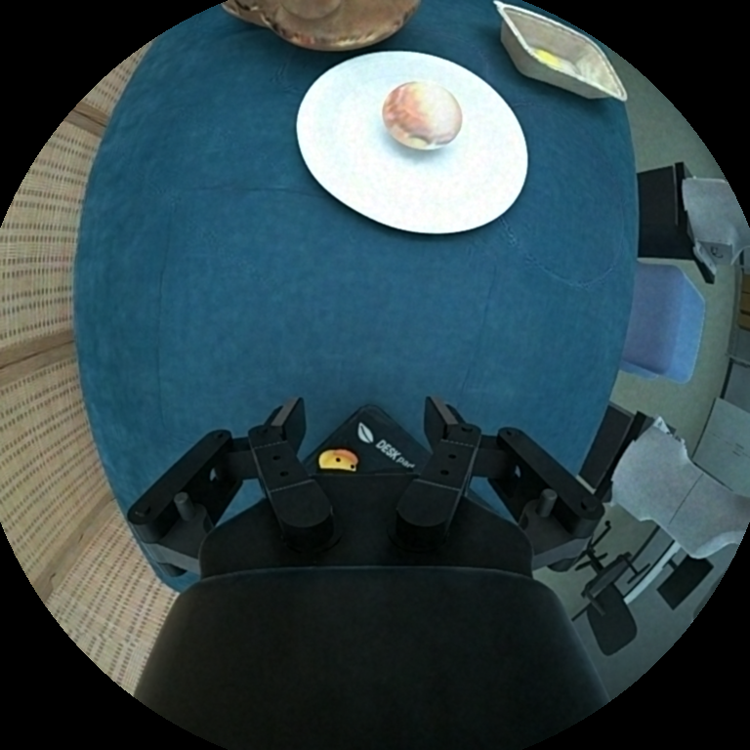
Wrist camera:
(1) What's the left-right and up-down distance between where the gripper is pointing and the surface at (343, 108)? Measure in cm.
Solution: 1.9 cm to the left and 24.3 cm up.
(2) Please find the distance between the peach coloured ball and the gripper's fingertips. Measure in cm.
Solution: About 20.7 cm straight-line.
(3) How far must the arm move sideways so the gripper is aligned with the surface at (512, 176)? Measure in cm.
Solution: Something like 13.1 cm to the right.
